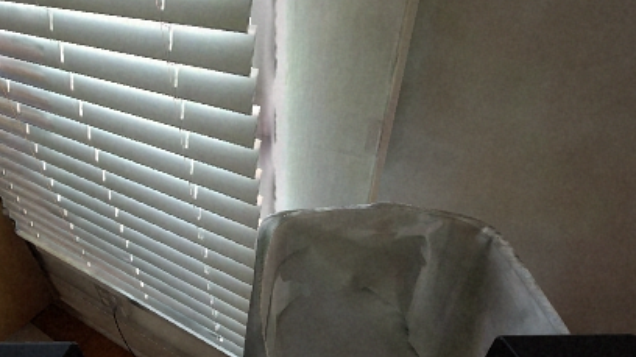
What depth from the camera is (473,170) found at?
47.5 cm

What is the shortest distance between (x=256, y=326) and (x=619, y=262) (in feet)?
1.383

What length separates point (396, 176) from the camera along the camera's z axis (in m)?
0.517

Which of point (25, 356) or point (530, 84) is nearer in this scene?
point (25, 356)

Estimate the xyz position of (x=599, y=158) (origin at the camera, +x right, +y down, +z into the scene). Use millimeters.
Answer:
(261, -16, 422)

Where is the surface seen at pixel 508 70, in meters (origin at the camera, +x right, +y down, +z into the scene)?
(0.175, -0.099, 0.414)

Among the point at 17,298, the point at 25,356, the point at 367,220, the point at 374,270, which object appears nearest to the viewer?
the point at 25,356

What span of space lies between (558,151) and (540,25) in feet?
0.407

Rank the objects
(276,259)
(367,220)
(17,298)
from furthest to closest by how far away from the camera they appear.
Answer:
(17,298) → (367,220) → (276,259)

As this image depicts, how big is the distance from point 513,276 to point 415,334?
0.144 meters

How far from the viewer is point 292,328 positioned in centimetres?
39.0

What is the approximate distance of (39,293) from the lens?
1324mm

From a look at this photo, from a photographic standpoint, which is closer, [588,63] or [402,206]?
[402,206]

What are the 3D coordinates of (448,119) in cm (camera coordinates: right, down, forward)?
(13.5, -6.1, 45.7)

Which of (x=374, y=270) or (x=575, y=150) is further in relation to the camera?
(x=575, y=150)

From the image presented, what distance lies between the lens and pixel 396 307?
39.6 centimetres

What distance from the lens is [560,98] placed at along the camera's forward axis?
41.0 cm

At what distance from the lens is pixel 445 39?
16.57 inches

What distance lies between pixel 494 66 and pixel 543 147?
0.317ft

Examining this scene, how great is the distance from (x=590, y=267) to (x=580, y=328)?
0.097 meters

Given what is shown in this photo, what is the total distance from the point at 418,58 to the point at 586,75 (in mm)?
143

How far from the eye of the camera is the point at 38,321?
1.311 m

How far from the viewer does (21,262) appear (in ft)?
4.031
